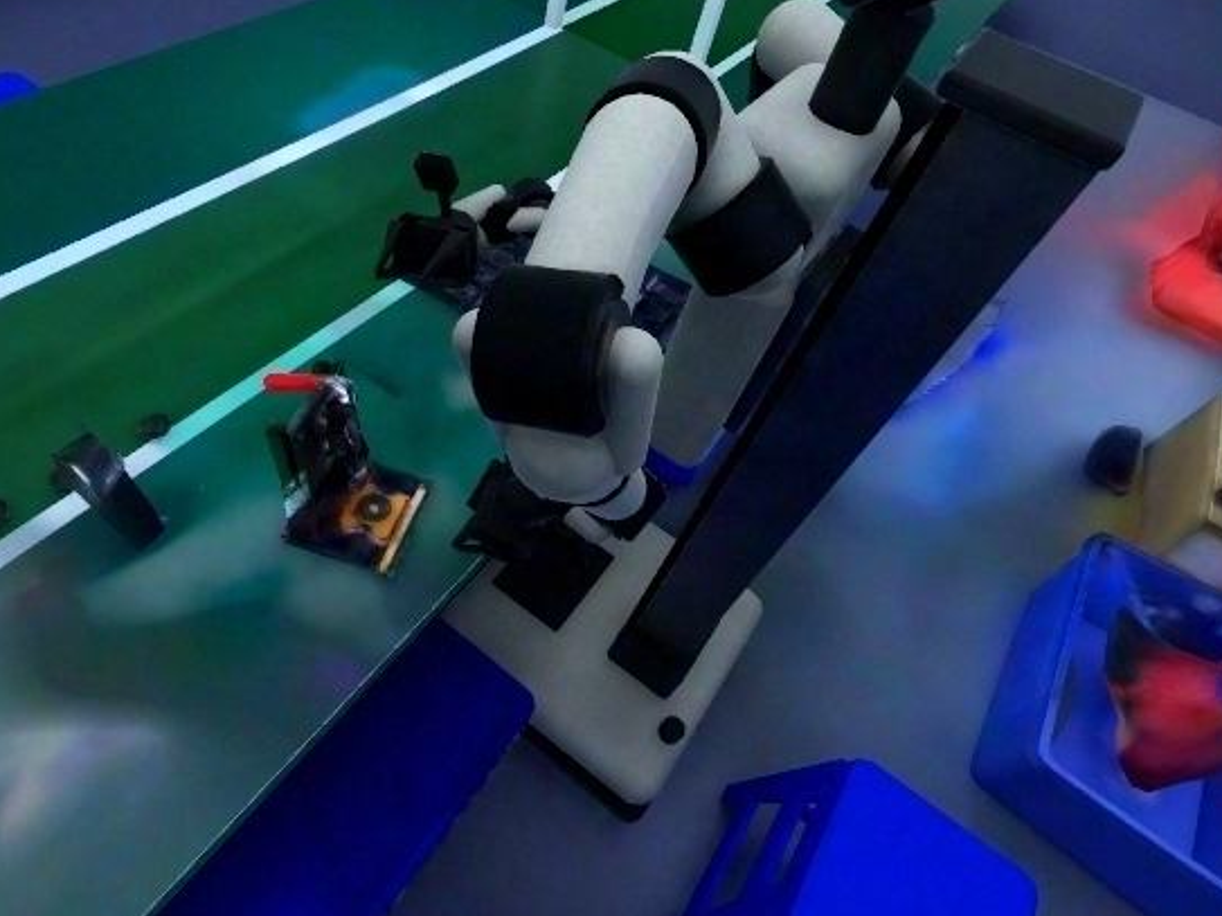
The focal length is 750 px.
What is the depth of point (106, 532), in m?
0.84
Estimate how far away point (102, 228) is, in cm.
113.1
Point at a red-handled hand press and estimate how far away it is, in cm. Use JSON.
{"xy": [331, 487], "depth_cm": 91.2}
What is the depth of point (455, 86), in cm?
154.1
